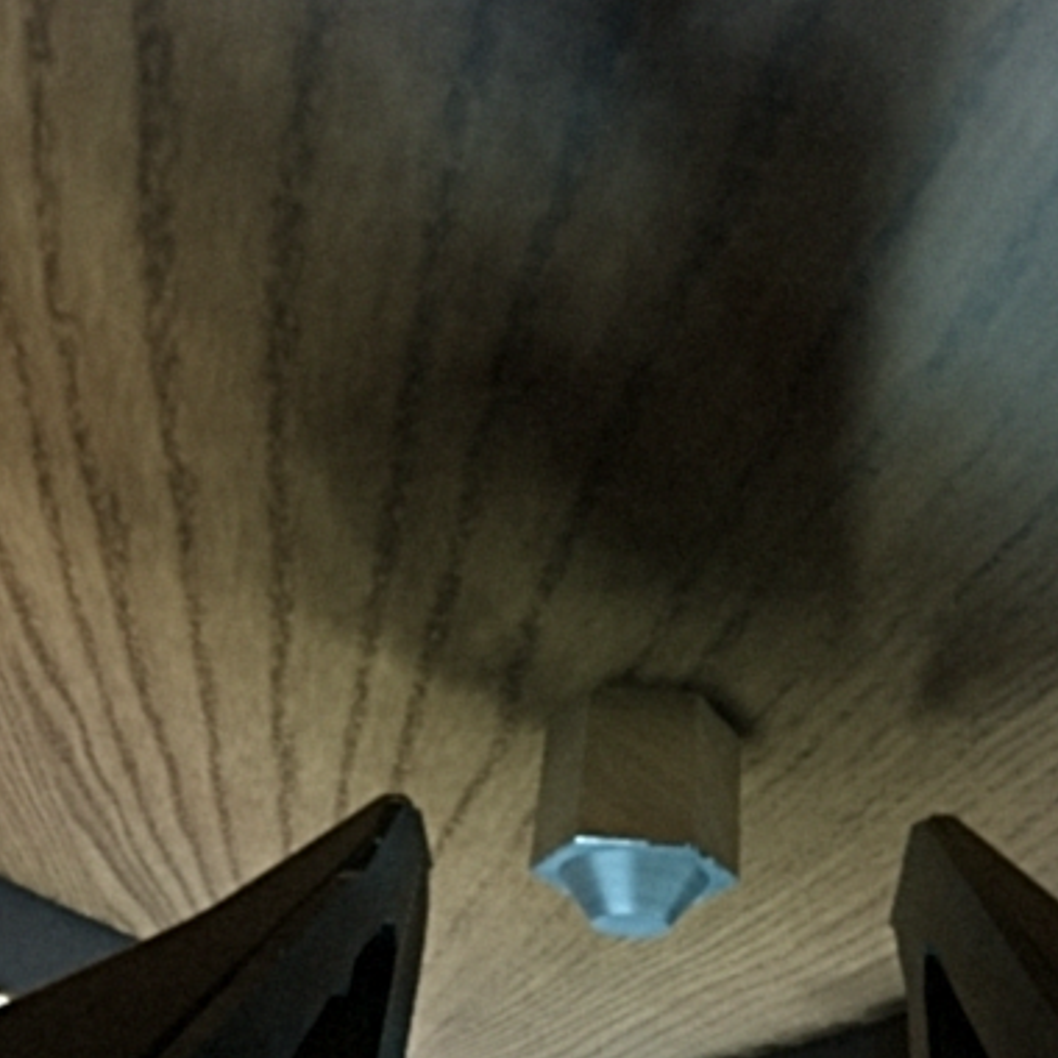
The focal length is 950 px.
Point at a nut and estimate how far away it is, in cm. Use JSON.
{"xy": [658, 836], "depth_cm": 10.1}
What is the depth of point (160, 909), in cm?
22.1
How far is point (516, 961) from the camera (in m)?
0.22
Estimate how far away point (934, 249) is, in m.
0.07
